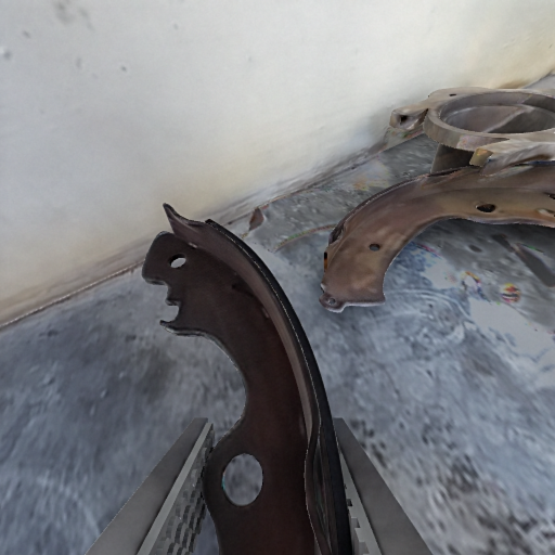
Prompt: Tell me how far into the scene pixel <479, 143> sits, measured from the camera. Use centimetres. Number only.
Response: 14.7

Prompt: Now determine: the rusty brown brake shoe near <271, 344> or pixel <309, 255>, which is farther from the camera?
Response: pixel <309, 255>

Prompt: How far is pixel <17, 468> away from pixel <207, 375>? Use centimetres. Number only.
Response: 10.8

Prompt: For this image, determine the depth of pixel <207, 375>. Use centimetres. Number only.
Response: 13.7

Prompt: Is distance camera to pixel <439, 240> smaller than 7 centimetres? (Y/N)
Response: N

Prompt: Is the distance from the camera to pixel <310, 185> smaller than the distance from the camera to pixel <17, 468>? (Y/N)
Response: N

